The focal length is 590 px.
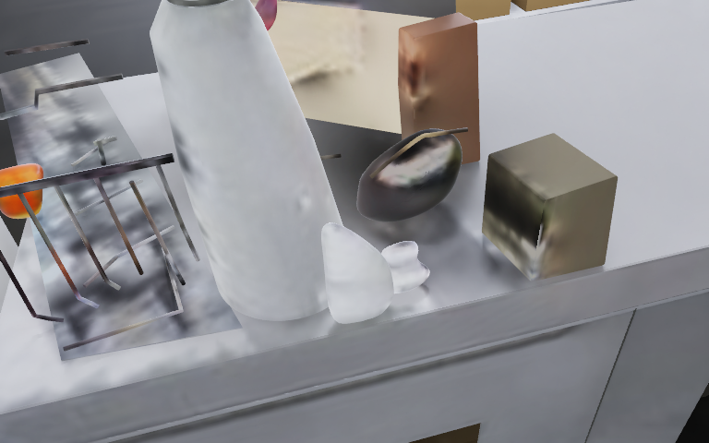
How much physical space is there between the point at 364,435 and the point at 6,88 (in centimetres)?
57.0

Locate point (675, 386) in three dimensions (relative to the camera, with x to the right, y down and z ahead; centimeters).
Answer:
(30.0, 15.4, 55.0)

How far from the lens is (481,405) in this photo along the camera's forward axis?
0.481 meters

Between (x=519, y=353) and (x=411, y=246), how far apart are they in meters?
0.138

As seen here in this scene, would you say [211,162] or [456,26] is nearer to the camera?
[211,162]

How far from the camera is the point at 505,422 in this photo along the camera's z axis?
50.8cm

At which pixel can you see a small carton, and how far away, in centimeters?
[544, 195], 36.4 centimeters

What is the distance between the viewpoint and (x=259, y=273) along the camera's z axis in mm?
365

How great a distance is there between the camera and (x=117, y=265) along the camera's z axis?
439 millimetres

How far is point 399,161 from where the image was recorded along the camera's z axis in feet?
1.435

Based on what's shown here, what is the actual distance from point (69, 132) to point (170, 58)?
36.2 centimetres

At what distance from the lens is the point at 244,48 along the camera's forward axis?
0.973 feet

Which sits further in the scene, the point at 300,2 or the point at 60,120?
the point at 60,120

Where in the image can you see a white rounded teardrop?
[357, 259]

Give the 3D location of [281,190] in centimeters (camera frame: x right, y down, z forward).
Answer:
(-4.2, -1.8, 33.7)

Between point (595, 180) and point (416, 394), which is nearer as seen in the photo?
point (595, 180)

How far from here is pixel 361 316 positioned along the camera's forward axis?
38.2cm

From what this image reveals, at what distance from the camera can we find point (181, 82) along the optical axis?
0.299 meters

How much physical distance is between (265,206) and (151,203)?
20.0 cm

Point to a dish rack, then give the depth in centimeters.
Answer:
(26,187), 33.2 centimeters
